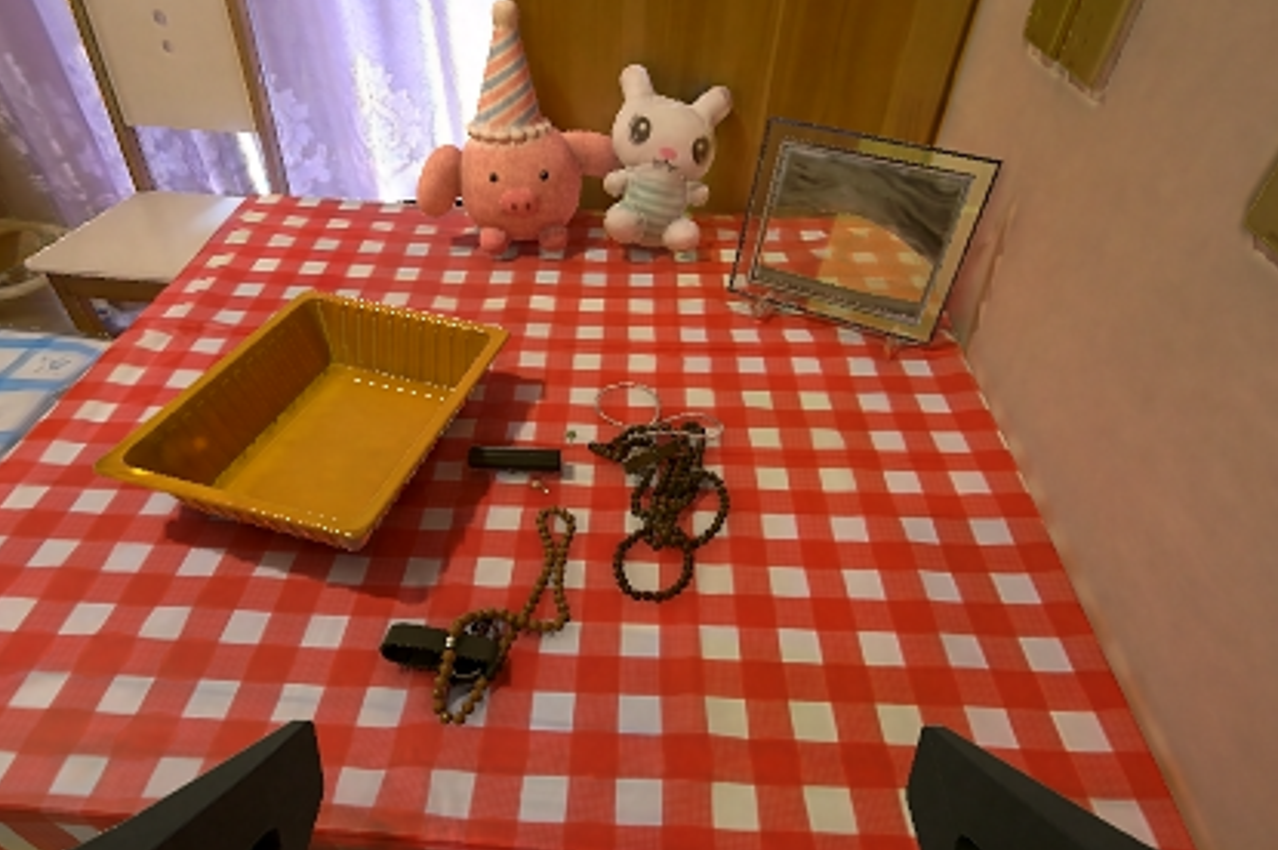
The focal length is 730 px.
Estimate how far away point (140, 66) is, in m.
1.505
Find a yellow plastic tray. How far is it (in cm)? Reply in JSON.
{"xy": [340, 364], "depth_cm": 68.4}
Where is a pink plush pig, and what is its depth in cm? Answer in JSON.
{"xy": [531, 189], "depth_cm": 78.3}
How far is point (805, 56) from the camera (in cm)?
78.8
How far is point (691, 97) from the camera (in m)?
0.824
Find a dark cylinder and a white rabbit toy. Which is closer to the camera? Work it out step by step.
Dark cylinder: pixel (540, 457), depth ≈ 57.7 cm
White rabbit toy: pixel (654, 195), depth ≈ 79.9 cm
Compare the depths: 57.7 < 79.9
Closer to the camera: dark cylinder
